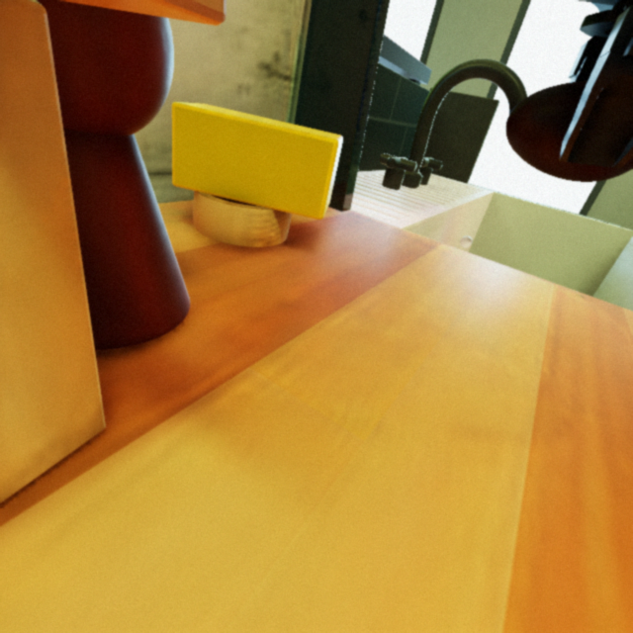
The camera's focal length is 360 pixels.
The camera depth at the yellow block located at column 266, row 152 is 13 centimetres.
Pixel column 185, row 26 appears at a camera distance of 15 centimetres.
The z-distance from the camera to pixel column 421, row 148 is 35 centimetres.
Pixel column 539, row 98 has a depth from the camera of 16 centimetres.
The range from the camera to pixel column 178, row 390 is 7 centimetres.
The photo places pixel column 454, row 385 at a depth of 9 centimetres.
Measured point to point, the yellow block located at column 266, row 152 and pixel column 539, row 119 are 12 centimetres apart.
Seen from the camera, pixel column 435, row 448 lies at a depth of 7 centimetres.
